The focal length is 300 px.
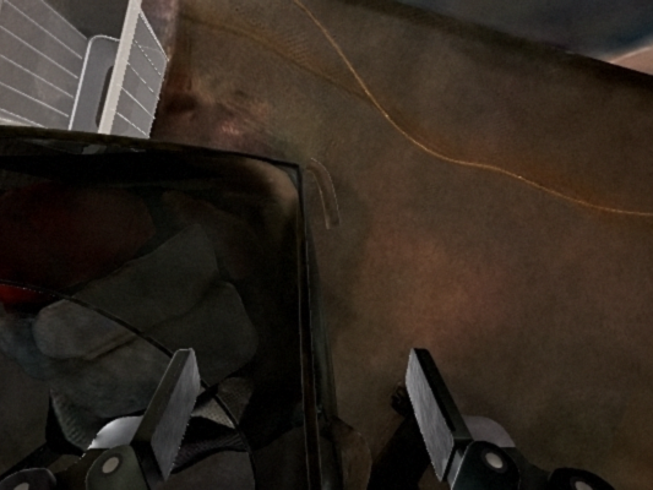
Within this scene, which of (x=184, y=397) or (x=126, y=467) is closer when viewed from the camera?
(x=126, y=467)

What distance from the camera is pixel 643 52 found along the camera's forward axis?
0.55 metres

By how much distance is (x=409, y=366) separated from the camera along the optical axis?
4.97 inches

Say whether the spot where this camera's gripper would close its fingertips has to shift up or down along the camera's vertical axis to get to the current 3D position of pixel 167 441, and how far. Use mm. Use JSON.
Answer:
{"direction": "down", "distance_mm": 20}

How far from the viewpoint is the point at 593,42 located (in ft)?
1.81

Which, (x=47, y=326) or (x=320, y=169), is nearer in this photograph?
(x=320, y=169)

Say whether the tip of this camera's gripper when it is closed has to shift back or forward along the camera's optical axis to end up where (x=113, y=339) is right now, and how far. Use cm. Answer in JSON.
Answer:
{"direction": "forward", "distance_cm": 14.1}

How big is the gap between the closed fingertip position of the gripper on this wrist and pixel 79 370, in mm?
287

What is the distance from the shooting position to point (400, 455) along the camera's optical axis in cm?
61.0

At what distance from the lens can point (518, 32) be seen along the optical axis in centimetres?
57.0

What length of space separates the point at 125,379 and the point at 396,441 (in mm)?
540

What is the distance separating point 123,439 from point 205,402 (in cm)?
29.4

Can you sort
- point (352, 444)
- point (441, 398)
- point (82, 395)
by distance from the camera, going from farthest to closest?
point (82, 395) → point (352, 444) → point (441, 398)

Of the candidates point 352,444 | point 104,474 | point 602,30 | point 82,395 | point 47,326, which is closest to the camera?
point 104,474

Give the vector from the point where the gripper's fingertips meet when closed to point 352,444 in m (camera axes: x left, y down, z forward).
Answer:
(-0.023, 0.057, 0.018)

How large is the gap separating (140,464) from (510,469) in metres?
0.10

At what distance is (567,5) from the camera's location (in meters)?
0.48

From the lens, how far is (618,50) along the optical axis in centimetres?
55.9

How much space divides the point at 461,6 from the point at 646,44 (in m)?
0.29

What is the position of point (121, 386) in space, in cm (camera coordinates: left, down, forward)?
(21.2, 14.5, 29.5)

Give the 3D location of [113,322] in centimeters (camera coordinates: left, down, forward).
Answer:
(20.8, 7.5, 27.7)

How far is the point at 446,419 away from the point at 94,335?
315mm

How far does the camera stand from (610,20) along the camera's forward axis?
49.3 centimetres

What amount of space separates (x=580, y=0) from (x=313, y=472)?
2.211 feet

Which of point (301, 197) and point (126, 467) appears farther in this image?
point (301, 197)

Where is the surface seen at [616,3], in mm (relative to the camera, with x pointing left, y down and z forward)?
(-403, -340, 458)

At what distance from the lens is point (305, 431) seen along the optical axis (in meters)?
0.11
